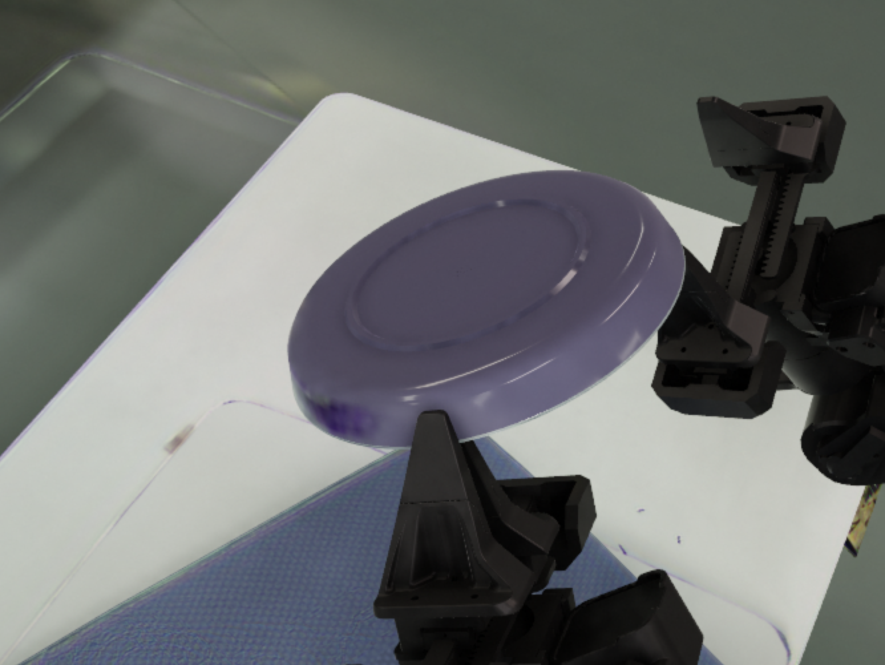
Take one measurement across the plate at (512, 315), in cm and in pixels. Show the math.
Physical size ≈ 17.1 cm
Opposite edges: (296, 402), (664, 218)
Apparent size = √((664 - 296)² + (402 - 218)²) = 411 px
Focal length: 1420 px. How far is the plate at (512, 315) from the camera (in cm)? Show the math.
Distance from the camera = focal length · physical size / apparent size = 1420 · 17.1 / 411 = 59.1 cm
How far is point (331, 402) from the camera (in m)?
0.57
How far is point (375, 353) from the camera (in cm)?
58.2
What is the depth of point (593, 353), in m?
0.54
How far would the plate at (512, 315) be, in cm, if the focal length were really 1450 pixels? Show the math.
Distance from the camera = focal length · physical size / apparent size = 1450 · 17.1 / 411 = 60.3 cm
